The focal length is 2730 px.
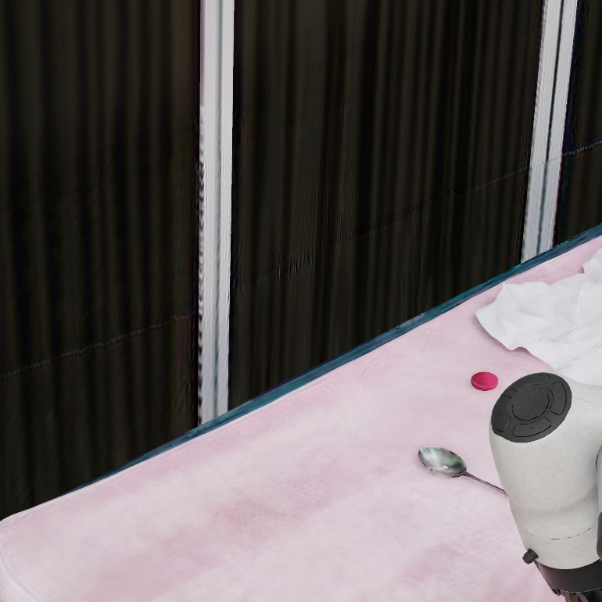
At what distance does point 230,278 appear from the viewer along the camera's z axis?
10.686ft

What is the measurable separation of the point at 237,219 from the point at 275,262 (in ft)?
0.323

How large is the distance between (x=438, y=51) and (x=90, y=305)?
517mm

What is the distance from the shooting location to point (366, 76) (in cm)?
321.4

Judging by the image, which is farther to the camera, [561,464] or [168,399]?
[168,399]

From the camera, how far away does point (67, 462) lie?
3.294 metres

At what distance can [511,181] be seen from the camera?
3469mm

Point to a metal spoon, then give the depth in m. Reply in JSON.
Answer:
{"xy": [456, 469], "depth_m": 2.816}

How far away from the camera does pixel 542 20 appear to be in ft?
10.997

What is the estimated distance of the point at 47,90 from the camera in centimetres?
298.4

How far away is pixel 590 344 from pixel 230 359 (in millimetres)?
529

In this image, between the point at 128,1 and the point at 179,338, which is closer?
the point at 128,1

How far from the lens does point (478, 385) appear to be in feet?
9.591

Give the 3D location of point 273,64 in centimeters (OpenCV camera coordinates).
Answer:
(-3.2, -26.9, 311.3)

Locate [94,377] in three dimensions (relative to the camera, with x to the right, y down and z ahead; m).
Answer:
(-0.244, 0.090, 3.235)

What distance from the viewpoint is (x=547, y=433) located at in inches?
86.15

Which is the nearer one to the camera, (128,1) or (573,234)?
(128,1)

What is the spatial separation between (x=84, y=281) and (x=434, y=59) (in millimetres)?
501
